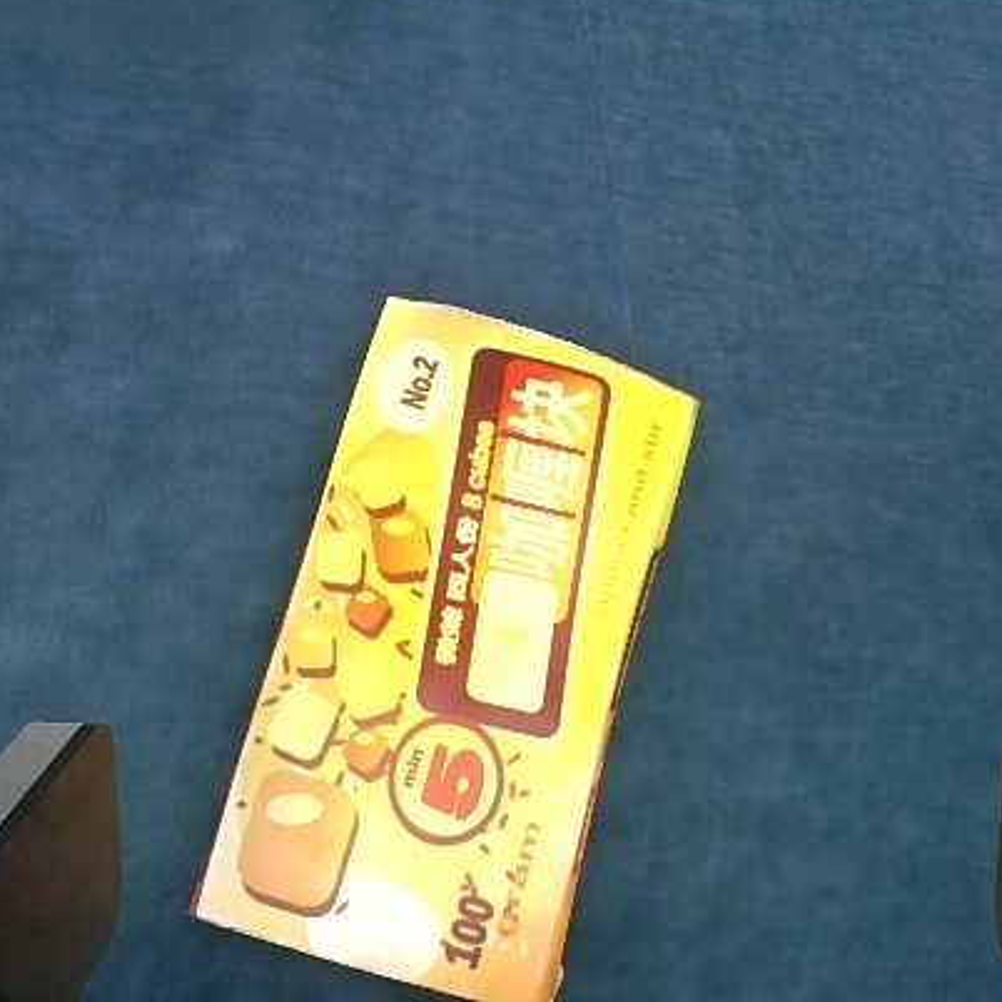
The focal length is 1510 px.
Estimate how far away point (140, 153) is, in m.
0.380
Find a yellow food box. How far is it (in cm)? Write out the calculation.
Pixel: (504, 616)
Edge pixels: (367, 971), (560, 339)
Apparent size = sqrt((560 - 367)**2 + (971 - 339)**2) = 661 px
Real size ~ 15.3 cm
Depth = focal length * real size / apparent size = 1510 * 15.3 / 661 = 35.0 cm
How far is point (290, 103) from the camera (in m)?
0.394
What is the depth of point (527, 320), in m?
0.388
